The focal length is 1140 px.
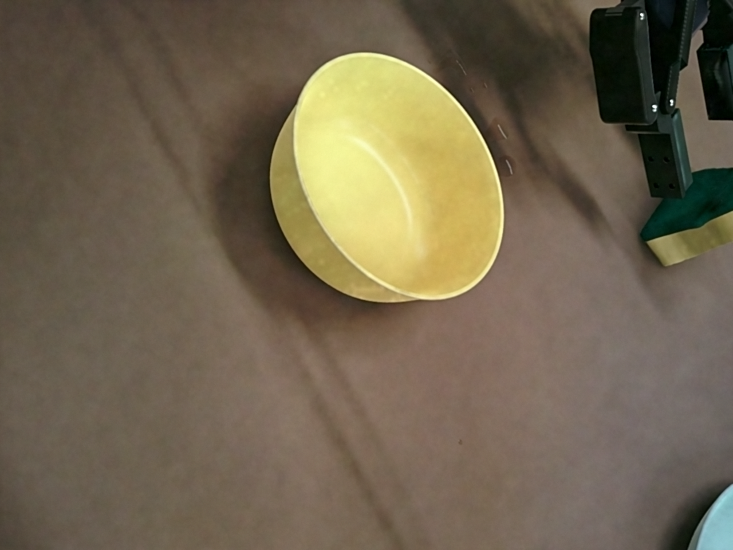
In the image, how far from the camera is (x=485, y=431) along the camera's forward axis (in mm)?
557

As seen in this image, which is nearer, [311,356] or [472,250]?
[311,356]

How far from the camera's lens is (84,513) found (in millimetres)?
422

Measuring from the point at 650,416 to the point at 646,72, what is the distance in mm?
192

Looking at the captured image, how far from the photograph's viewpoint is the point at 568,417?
596 millimetres

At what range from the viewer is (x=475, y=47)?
65.1 cm

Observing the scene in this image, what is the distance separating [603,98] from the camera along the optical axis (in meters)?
0.586

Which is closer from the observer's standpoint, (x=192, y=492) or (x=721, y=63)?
(x=192, y=492)

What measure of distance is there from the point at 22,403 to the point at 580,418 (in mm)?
301

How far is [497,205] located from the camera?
1.794 ft

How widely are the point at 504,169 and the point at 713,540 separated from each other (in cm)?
23.3

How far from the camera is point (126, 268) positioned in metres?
0.467

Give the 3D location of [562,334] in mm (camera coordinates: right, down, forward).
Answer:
(105, 32, 615)

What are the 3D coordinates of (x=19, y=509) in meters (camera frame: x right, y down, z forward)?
(-0.124, 0.083, 0.408)

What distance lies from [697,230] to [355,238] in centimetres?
23.0

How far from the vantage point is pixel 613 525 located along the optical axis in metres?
0.590

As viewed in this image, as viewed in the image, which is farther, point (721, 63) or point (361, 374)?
point (721, 63)

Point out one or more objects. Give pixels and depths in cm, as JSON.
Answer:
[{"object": "small yellow dish", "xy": [370, 157], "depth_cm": 56.6}]
